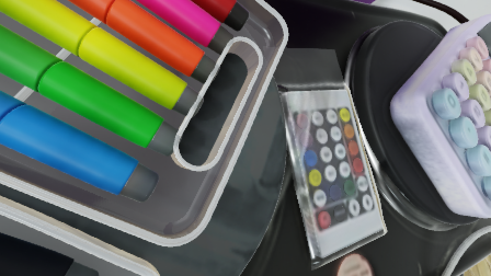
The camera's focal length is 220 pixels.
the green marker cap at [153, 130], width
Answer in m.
0.011 meters
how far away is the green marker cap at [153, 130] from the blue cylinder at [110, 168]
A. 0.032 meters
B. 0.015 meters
B.
